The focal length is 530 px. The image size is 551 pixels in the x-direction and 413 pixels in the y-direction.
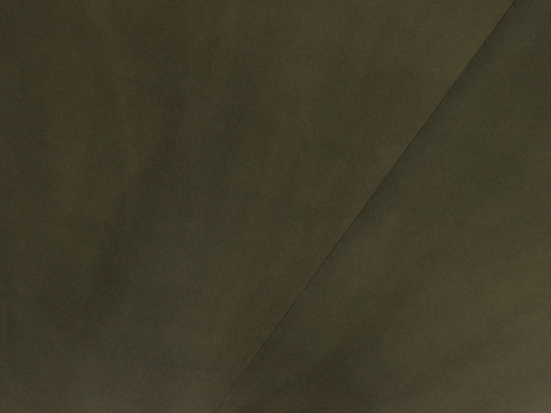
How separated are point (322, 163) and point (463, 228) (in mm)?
165

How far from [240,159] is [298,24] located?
87 millimetres

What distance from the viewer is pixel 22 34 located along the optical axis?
0.24m

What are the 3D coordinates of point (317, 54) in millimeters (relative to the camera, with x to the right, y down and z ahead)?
(20, -72, 252)

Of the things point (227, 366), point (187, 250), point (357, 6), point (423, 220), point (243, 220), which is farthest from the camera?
point (227, 366)

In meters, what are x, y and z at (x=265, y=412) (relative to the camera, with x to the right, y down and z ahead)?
(-0.013, 0.268, 0.677)

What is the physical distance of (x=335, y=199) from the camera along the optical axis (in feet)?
1.07

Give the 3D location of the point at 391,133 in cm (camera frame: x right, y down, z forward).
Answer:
(6.3, -4.0, 28.8)

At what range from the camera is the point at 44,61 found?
25.4 cm

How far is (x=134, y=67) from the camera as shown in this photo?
0.26 m

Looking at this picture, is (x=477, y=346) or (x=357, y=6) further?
(x=477, y=346)

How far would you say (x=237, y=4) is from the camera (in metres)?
0.23

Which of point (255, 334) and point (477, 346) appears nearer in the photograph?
point (255, 334)

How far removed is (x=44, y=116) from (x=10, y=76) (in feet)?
0.09

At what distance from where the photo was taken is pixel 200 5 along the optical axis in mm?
234

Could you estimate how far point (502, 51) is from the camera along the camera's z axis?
29.6 cm

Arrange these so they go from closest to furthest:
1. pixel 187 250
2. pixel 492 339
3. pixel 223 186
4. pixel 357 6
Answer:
1. pixel 357 6
2. pixel 223 186
3. pixel 187 250
4. pixel 492 339

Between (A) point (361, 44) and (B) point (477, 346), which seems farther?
(B) point (477, 346)

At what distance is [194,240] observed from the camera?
0.35 m

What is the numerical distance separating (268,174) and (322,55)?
83mm

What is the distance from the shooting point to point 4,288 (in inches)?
15.44

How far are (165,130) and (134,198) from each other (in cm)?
5.9

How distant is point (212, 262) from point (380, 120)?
0.524 feet
